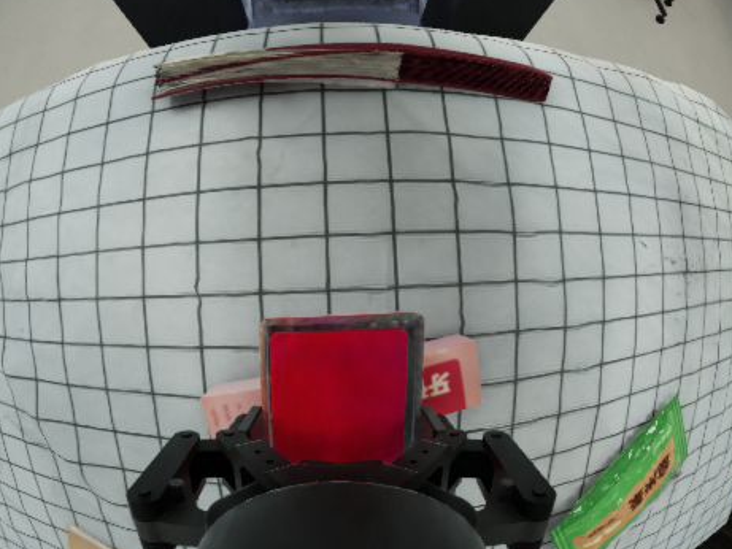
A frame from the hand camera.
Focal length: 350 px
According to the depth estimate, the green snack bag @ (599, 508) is twenty-three centimetres from the camera.
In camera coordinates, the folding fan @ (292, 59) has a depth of twenty-two centimetres.
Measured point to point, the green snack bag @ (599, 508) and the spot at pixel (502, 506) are twenty-seven centimetres apart.
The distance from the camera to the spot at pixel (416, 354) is eighteen centimetres.
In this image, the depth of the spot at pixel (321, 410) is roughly seventeen centimetres.
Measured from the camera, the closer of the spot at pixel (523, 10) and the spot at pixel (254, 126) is the spot at pixel (254, 126).
